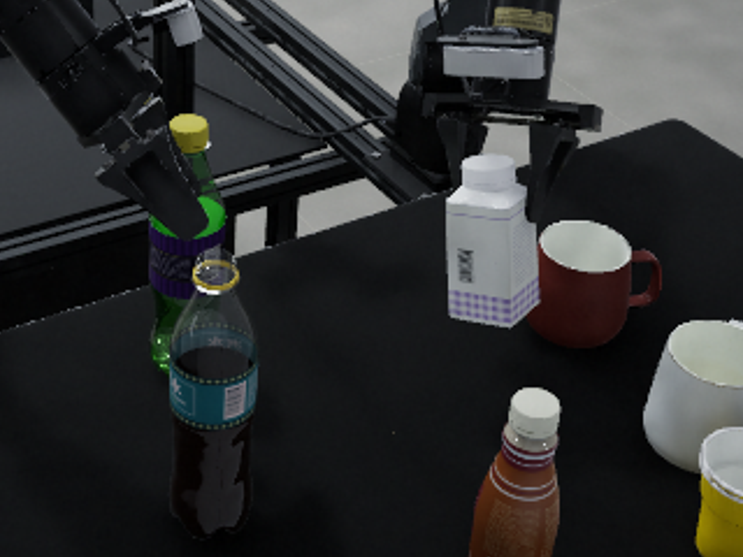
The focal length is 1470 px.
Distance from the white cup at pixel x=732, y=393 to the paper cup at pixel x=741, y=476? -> 6.4 cm
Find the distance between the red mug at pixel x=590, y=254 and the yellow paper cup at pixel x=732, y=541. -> 33.0 cm
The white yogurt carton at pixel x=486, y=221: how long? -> 13.4 cm
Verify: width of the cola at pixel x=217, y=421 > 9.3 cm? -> No
